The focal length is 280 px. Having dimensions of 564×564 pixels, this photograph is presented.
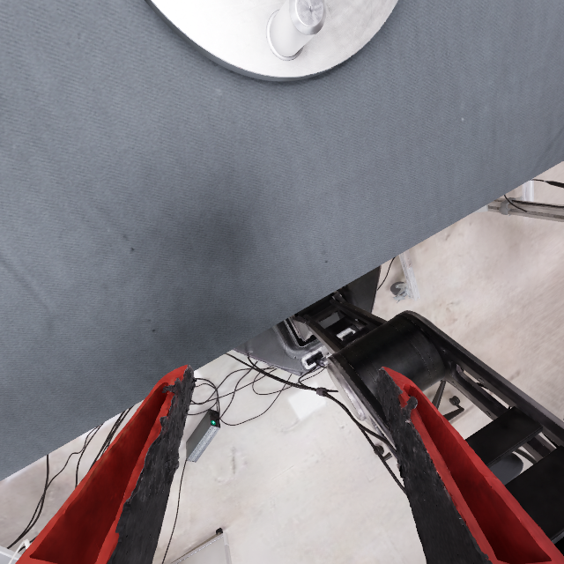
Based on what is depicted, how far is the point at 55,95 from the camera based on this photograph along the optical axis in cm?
11.1

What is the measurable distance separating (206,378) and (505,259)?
172.7 centimetres

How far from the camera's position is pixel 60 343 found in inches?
5.72

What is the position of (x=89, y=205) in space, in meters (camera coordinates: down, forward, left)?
(-0.034, 0.128, 0.086)

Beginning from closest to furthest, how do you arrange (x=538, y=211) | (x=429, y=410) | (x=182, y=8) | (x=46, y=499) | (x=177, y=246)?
(x=429, y=410)
(x=182, y=8)
(x=177, y=246)
(x=538, y=211)
(x=46, y=499)

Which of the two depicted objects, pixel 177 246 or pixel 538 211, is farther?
pixel 538 211

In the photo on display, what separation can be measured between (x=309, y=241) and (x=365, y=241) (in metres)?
0.039

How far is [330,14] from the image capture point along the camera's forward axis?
12.4cm

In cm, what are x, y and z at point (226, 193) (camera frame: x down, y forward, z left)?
(-4.5, 14.5, 2.8)

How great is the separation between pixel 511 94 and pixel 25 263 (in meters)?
0.285

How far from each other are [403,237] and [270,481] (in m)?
1.896

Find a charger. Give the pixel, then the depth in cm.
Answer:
[198,446], 126.0 cm

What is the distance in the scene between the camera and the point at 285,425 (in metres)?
1.525

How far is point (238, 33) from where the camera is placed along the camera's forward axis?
0.116m

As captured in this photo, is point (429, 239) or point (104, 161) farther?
point (429, 239)

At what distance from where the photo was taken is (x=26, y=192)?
0.119m

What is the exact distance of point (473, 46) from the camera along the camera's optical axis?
15.9 centimetres

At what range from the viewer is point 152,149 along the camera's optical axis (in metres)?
0.128
